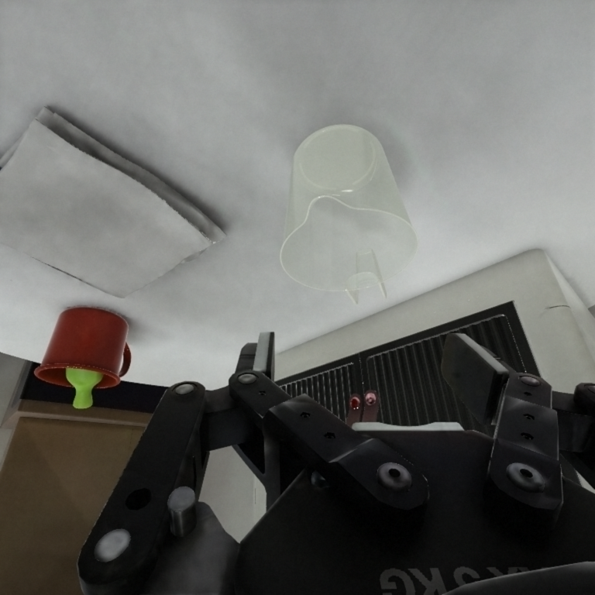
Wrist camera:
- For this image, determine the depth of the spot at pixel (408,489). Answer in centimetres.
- 6 cm.
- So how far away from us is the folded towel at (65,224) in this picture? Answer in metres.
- 0.28 m.
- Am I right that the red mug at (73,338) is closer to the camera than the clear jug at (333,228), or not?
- No.
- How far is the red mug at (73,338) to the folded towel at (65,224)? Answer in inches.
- 7 in.
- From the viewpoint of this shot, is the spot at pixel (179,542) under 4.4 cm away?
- No.
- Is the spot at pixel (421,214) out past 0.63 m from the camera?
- No.
